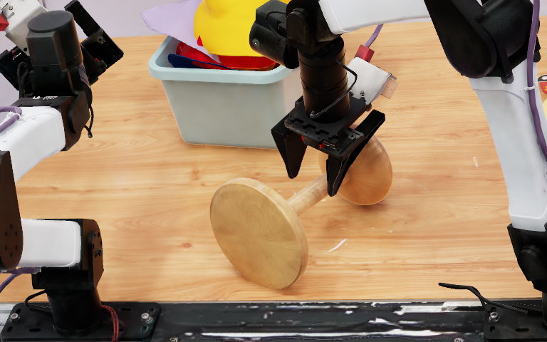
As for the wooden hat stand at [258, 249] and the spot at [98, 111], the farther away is the spot at [98, 111].
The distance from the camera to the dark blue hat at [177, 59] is 2.08 m.
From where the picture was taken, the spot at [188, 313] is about 1.84 m away.
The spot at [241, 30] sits 2.01 m from the camera.
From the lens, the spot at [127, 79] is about 2.36 m away.
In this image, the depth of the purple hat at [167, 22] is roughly 2.10 m.
